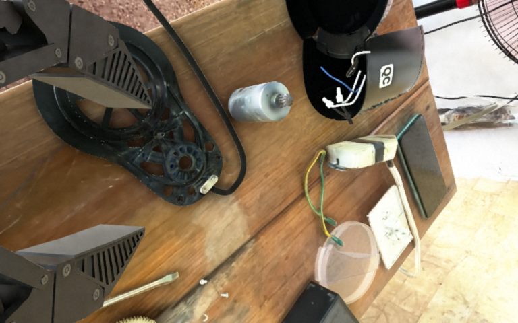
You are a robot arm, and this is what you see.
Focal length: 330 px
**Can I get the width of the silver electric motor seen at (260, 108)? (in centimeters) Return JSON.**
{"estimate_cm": 3.5}

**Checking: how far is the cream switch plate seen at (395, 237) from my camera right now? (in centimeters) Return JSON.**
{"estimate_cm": 50.0}

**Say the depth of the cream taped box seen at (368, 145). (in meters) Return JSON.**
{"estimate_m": 0.404}

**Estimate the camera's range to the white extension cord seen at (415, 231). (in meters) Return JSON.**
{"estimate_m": 0.540}

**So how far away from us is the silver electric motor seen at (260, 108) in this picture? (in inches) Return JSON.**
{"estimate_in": 11.5}

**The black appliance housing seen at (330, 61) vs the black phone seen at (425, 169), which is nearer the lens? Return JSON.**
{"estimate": "black appliance housing"}

